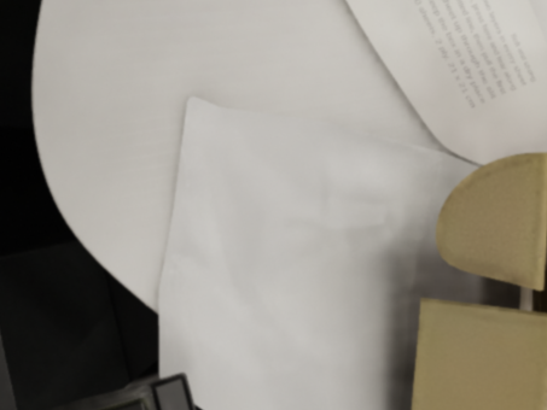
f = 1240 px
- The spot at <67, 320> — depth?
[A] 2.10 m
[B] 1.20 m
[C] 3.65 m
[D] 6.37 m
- [B]
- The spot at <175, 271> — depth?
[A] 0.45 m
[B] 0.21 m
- [A]
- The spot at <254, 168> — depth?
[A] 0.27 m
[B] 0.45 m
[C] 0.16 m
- [B]
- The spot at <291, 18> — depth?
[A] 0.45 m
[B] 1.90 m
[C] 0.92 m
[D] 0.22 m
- [A]
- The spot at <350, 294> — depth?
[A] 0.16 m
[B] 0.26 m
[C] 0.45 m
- [C]
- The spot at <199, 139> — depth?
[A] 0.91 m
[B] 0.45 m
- [B]
